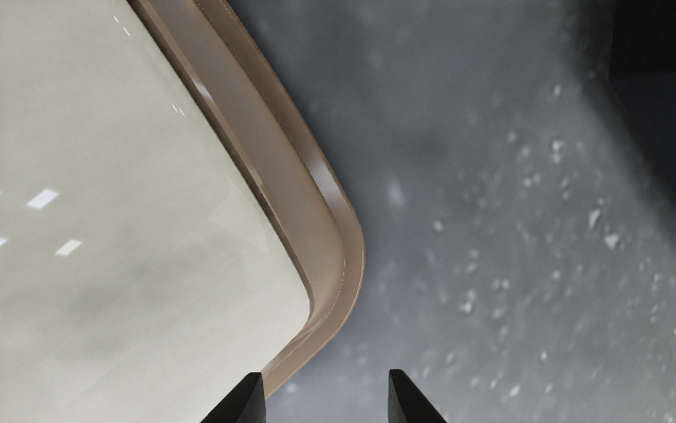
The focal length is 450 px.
**Question:** What lateral and vertical jog brings the TCP onto the line toward pixel (254, 111)? (in mm)
**Answer:** left: 21 / up: 56

**Question:** Lateral offset direction of pixel (537, 196) relative to the TCP: left or right?
**Answer:** right

**Question:** how far left-right is pixel (536, 77) relative to the hand
(in mm)
**Answer:** right: 109

**Question:** For the hand to aim right at pixel (536, 77), up or down according to its camera?
**Answer:** up

